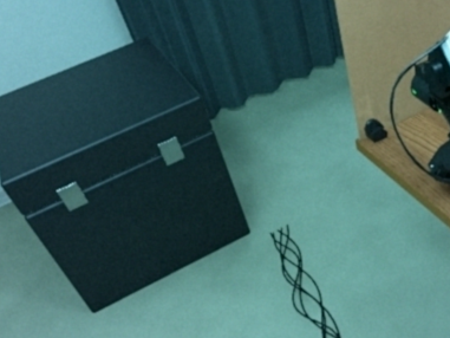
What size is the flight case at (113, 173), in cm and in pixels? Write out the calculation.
Physical size: about 81.4 cm
Endpoints: (71, 67), (157, 281)
Apparent size = sqrt((157 - 71)^2 + (281 - 67)^2) = 231 px
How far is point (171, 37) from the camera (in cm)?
249.5
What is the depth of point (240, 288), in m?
1.952
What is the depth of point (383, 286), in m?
1.838
